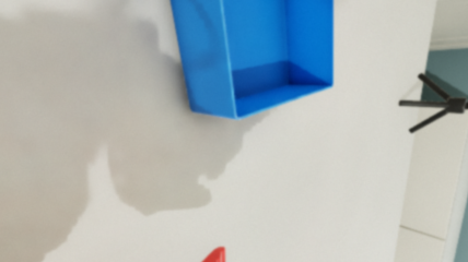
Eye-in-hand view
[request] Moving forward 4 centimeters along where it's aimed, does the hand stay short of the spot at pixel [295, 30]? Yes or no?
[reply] Yes
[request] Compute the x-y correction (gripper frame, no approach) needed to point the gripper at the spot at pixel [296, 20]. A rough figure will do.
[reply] 4 centimeters to the right; 15 centimeters up
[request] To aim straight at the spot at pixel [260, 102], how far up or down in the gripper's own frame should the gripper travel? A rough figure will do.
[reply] 9 centimeters up
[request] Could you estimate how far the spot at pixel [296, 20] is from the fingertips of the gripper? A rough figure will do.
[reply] ~18 centimeters
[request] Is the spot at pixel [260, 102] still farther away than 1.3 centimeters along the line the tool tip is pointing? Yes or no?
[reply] Yes
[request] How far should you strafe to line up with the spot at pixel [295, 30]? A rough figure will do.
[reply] 4 centimeters to the right
